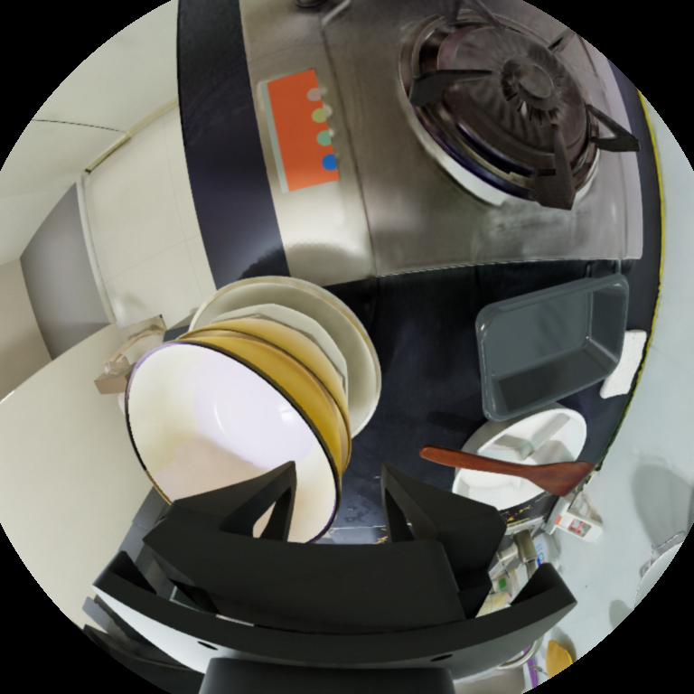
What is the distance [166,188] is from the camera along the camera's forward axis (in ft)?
2.727

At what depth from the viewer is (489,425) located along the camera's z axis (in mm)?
261

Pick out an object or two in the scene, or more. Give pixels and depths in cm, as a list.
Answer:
- brown wooden spatula [563, 472]: 25.7 cm
- dark grey rectangular dish [554, 336]: 22.1 cm

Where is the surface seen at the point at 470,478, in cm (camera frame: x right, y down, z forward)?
(17.3, 18.4, 31.8)

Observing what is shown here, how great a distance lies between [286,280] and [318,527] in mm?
146

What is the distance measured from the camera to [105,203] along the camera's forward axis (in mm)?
837

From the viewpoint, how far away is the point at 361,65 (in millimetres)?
128

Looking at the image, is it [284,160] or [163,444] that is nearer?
[163,444]

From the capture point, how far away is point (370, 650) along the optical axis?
22 millimetres

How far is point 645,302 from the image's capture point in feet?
0.626

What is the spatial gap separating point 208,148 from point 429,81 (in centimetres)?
18.8

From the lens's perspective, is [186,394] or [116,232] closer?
[186,394]

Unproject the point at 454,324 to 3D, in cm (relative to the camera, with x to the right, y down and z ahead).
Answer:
(9.7, -2.0, 23.0)

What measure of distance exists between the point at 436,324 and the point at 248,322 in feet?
0.532

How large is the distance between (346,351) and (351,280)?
2.43 inches

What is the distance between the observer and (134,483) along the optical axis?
1.035 meters

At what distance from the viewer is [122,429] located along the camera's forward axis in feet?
3.503

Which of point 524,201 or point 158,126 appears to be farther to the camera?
point 158,126
